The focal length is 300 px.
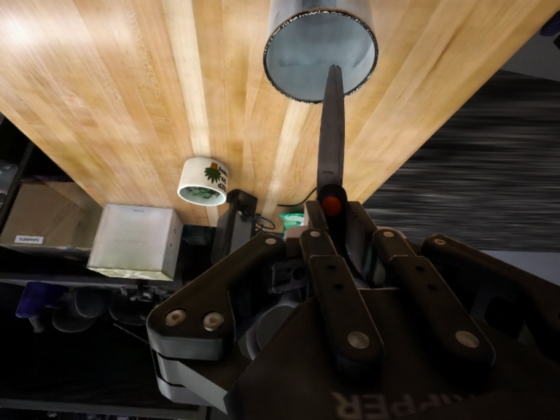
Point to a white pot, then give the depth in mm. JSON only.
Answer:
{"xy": [205, 181], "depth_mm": 480}

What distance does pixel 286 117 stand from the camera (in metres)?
0.399

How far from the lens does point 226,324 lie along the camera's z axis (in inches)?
3.07

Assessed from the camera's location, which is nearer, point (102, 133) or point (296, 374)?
point (296, 374)

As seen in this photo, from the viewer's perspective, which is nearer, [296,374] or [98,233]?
[296,374]

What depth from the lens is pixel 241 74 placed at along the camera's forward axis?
1.105 ft

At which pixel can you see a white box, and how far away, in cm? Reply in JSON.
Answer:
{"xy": [117, 253], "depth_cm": 67.1}

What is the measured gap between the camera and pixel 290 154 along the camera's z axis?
48.1 centimetres

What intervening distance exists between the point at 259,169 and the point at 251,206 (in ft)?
0.384

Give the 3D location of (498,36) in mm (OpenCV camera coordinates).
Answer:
(202, -160, 281)

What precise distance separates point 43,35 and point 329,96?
30.6 centimetres

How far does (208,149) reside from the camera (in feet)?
1.570

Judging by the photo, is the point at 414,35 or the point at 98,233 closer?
the point at 414,35

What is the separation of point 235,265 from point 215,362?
0.105 ft

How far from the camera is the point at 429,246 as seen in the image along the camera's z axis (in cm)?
11.8

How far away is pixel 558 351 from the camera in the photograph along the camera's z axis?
80 millimetres

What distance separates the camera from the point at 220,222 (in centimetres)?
61.4

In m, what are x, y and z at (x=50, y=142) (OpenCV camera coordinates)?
(-0.365, -0.107, 0.483)

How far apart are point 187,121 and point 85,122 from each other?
0.149 m
